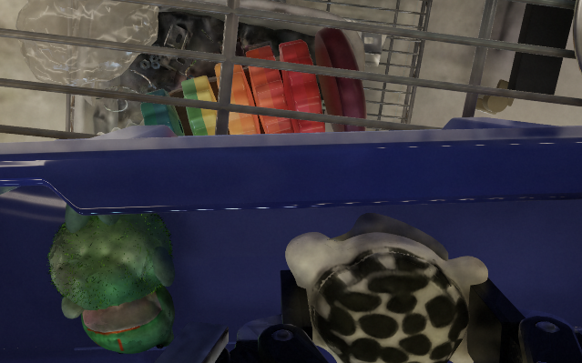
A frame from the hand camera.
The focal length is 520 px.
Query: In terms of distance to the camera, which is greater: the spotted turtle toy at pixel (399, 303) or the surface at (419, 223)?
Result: surface at (419, 223)
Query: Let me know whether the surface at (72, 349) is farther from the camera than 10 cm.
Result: yep
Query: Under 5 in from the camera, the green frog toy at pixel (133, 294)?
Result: nope
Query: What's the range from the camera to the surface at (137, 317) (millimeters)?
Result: 203
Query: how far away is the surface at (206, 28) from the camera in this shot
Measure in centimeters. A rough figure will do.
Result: 73
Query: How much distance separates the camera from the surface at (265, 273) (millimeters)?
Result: 232
